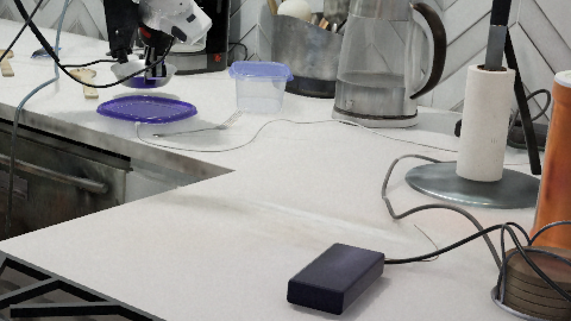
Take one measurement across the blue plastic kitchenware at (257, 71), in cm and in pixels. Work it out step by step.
Actual size: about 11.8 cm
Opposite edges: (228, 71), (290, 71)
Size in the image = 290 - 228 = 62 px
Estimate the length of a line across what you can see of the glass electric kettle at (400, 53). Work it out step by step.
Actual size: about 18.9 cm
Opposite edges: (341, 45), (444, 60)
Size in the image = sqrt((444 - 341)^2 + (60 - 45)^2) = 104 px
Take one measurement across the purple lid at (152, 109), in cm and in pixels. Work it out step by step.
Actual size: about 17.9 cm
Opposite edges: (99, 103), (193, 115)
Size in the image = sqrt((193 - 99)^2 + (115 - 103)^2) = 95 px
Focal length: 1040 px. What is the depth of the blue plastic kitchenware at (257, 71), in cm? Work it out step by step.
Depth = focal length * actual size / size in the image = 1040 * 11.8 / 62 = 197.9 cm
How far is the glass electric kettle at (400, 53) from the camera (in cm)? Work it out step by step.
Depth = focal length * actual size / size in the image = 1040 * 18.9 / 104 = 189.0 cm
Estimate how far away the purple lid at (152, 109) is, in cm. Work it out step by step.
Depth = focal length * actual size / size in the image = 1040 * 17.9 / 95 = 196.0 cm
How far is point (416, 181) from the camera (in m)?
1.548
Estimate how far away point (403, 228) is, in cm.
137.4
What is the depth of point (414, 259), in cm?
123.5
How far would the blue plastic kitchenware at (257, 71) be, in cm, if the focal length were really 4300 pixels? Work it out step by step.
Depth = focal length * actual size / size in the image = 4300 * 11.8 / 62 = 818.4 cm
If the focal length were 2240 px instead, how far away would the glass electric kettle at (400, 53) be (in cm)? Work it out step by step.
Depth = focal length * actual size / size in the image = 2240 * 18.9 / 104 = 407.1 cm
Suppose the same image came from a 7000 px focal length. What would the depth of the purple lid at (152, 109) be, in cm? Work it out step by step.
Depth = focal length * actual size / size in the image = 7000 * 17.9 / 95 = 1318.9 cm
